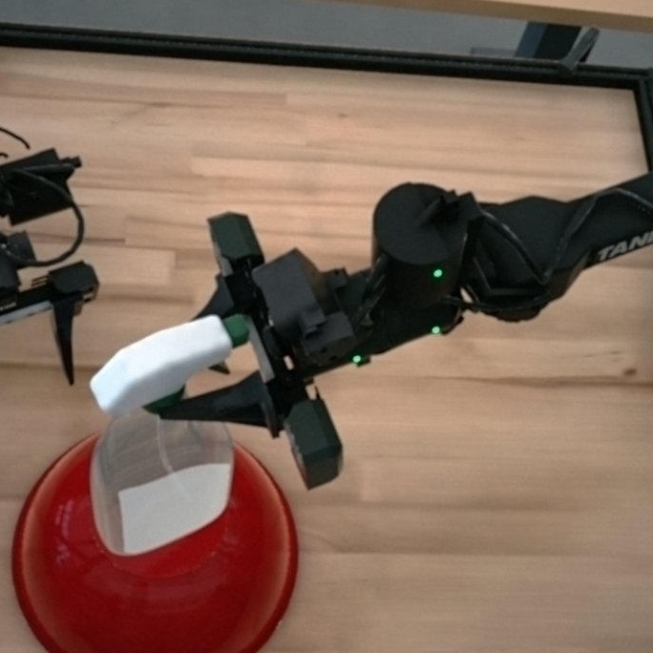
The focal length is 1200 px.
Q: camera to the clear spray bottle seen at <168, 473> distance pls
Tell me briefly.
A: The z-distance from the camera to the clear spray bottle seen at <168, 473> is 0.847 m.
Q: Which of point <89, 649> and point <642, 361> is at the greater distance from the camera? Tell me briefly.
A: Of point <89, 649> and point <642, 361>, the more remote from the camera is point <642, 361>.
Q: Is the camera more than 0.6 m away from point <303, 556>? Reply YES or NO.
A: YES
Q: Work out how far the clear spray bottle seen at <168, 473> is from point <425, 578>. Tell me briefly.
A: Going straight from the clear spray bottle seen at <168, 473> to point <425, 578> covers 0.361 m.
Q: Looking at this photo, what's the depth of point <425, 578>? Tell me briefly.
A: In camera coordinates, point <425, 578> has a depth of 1.115 m.
